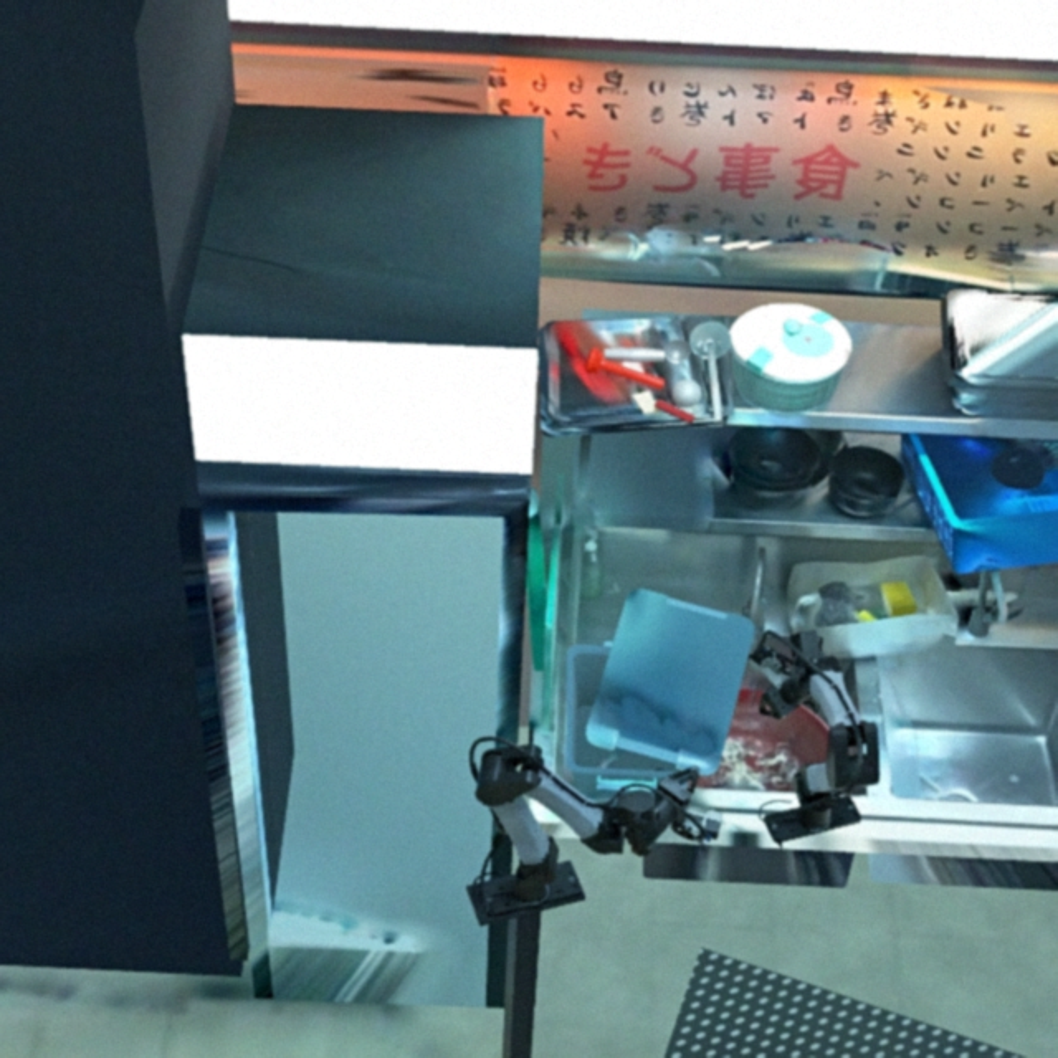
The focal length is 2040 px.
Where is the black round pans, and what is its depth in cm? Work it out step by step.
Pixel: (880, 476)
Edge pixels: (828, 481), (904, 481)
Apparent size = 904 - 828 = 76 px
Real size ≈ 16.8 cm
Depth = focal length * real size / apparent size = 2040 * 16.8 / 76 = 450.9 cm
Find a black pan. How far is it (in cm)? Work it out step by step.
Pixel: (781, 458)
Edge pixels: (729, 456), (821, 460)
Apparent size = sqrt((821 - 729)^2 + (460 - 456)^2) = 92 px
Real size ≈ 19.1 cm
Depth = focal length * real size / apparent size = 2040 * 19.1 / 92 = 423.5 cm
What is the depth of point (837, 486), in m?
4.245
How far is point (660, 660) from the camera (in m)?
4.156
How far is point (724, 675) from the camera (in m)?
4.145
